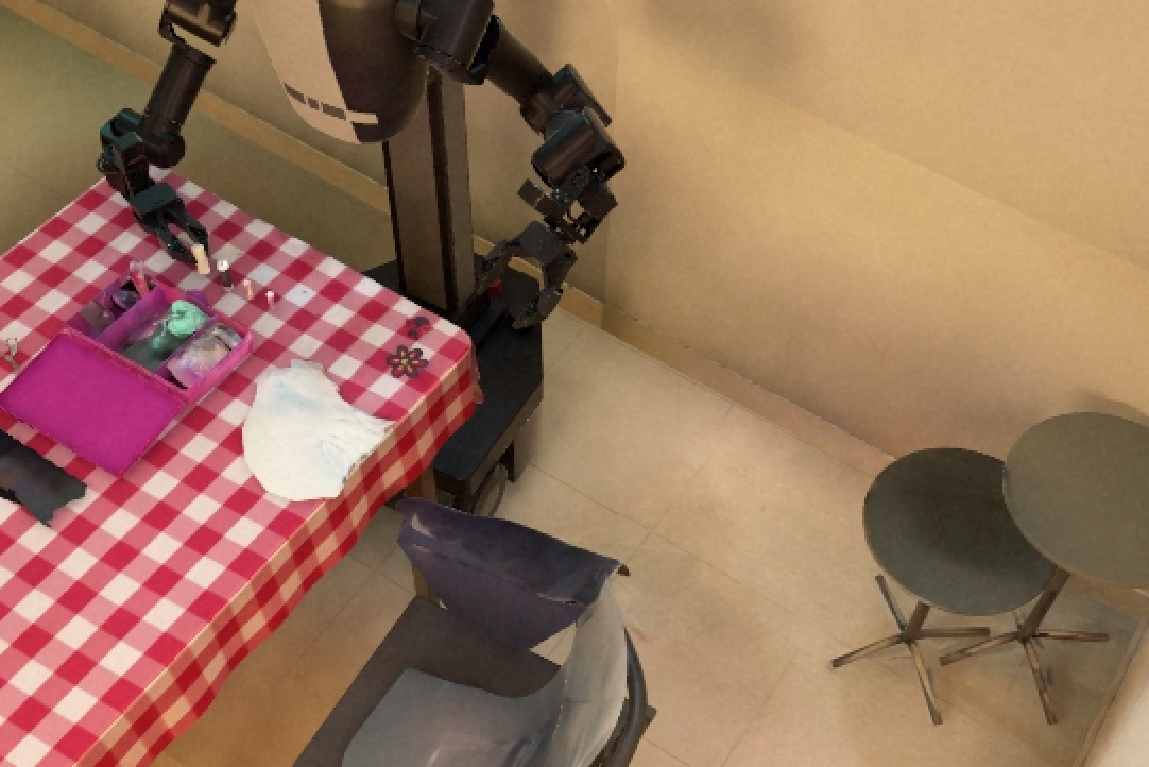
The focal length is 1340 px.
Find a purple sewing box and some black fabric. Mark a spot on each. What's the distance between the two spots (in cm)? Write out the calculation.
Purple sewing box: at (92, 400), depth ~ 229.4 cm
Black fabric: at (15, 476), depth ~ 219.6 cm
Offset across the image ~ 15.9 cm
Depth offset = 229.4 - 219.6 = 9.8 cm
Distance = sqrt(offset across the image**2 + depth offset**2) = sqrt(15.9**2 + 9.8**2) = 18.7 cm
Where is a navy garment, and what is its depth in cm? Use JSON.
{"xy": [527, 604], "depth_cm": 225.6}
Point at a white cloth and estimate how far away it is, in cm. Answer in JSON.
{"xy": [283, 438], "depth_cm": 225.0}
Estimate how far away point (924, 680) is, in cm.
290.3
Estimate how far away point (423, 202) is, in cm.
272.7
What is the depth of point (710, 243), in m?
3.03
